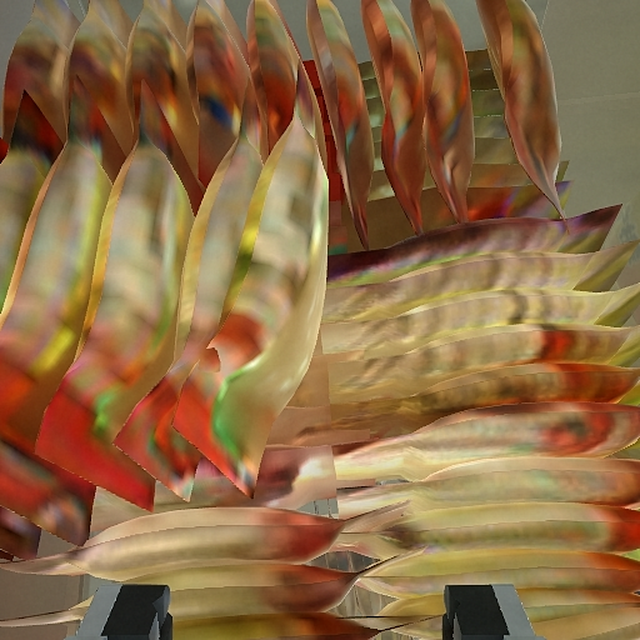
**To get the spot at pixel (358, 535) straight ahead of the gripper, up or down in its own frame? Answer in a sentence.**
In the tool frame, the vertical direction toward the spot at pixel (358, 535) is down.

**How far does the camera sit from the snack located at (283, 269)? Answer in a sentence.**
Relative to the camera, the snack located at (283, 269) sits at a depth of 16.1 centimetres.

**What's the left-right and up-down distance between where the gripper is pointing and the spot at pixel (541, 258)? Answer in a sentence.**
Centering the claw on the spot at pixel (541, 258) means moving it 8.4 centimetres to the right and 5.7 centimetres up.

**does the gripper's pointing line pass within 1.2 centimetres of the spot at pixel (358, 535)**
no

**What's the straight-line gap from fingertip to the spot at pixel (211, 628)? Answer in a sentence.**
Right now, the spot at pixel (211, 628) is 4.8 centimetres from the gripper tips.

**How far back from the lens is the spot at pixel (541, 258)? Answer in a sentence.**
Relative to the camera, the spot at pixel (541, 258) sits at a depth of 23.9 centimetres.

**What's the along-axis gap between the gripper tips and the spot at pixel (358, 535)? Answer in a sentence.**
Along the gripper's pointing direction, the spot at pixel (358, 535) lies ahead of the fingertips by 5.3 centimetres.

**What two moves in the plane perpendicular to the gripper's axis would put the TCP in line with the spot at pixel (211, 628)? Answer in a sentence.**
Aligning the claw with the spot at pixel (211, 628) in gripper coordinates takes 2.7 centimetres to the left and 3.0 centimetres down.

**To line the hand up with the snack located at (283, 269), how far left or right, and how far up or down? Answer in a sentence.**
Centering the claw on the snack located at (283, 269) means moving it 0.6 centimetres to the left and 7.0 centimetres up.

